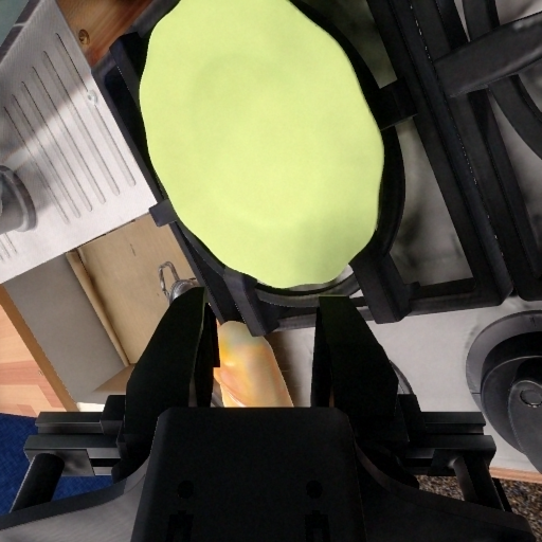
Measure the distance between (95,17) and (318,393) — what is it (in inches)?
8.16

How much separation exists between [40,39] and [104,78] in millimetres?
81

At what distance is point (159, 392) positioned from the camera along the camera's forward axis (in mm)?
105

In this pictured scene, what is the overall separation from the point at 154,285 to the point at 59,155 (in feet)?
0.671

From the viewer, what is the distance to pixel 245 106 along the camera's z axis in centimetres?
15.8

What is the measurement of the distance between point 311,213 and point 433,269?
47mm

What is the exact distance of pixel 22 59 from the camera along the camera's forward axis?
0.927 ft

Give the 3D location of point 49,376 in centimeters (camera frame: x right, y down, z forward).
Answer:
(-23.0, 10.9, 51.8)

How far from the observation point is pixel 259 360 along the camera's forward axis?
218 mm

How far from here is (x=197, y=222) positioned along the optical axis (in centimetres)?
19.6

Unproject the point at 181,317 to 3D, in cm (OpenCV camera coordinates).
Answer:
(-2.2, 1.1, 12.4)

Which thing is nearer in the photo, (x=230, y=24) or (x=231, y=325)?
(x=230, y=24)

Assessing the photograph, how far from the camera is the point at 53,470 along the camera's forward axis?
0.333ft

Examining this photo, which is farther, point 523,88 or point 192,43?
point 192,43

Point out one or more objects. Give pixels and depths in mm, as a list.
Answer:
- light green plate (218,136): 173 mm

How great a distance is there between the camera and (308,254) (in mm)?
164

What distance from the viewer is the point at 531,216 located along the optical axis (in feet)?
0.467

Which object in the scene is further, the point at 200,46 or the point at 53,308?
the point at 53,308
